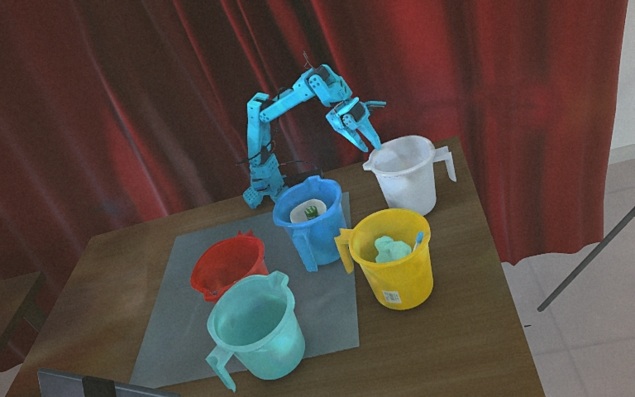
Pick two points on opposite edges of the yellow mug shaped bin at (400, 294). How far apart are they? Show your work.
True size ≈ 15.7 cm
Opposite edges: (373, 213), (411, 308)
Size in pixels = √((411 − 373)² + (308 − 213)²) = 102 px
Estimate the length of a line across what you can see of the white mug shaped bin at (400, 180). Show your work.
True size ≈ 14.1 cm
Opposite edges: (382, 193), (448, 150)
Size in pixels = √((448 − 382)² + (193 − 150)²) = 79 px
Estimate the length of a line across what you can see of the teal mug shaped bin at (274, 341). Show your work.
True size ≈ 14.7 cm
Opposite edges: (236, 282), (264, 379)
Size in pixels = √((264 − 236)² + (379 − 282)²) = 101 px
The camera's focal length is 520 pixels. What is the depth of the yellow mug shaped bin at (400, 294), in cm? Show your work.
Distance from the camera = focal length × true size ÷ size in pixels = 520 × 15.7 ÷ 102 = 80.0 cm
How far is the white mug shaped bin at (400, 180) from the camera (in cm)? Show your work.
Distance from the camera = focal length × true size ÷ size in pixels = 520 × 14.1 ÷ 79 = 92.8 cm
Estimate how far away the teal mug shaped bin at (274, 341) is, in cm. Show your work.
Distance from the camera = focal length × true size ÷ size in pixels = 520 × 14.7 ÷ 101 = 75.7 cm
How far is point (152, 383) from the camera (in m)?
0.86
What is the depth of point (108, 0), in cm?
125.1
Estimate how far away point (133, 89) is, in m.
1.39
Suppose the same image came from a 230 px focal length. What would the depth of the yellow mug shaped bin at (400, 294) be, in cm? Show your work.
Distance from the camera = focal length × true size ÷ size in pixels = 230 × 15.7 ÷ 102 = 35.4 cm
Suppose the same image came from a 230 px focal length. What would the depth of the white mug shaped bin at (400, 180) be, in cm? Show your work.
Distance from the camera = focal length × true size ÷ size in pixels = 230 × 14.1 ÷ 79 = 41.1 cm
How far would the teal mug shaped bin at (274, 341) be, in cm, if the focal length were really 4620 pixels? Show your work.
Distance from the camera = focal length × true size ÷ size in pixels = 4620 × 14.7 ÷ 101 = 672.4 cm
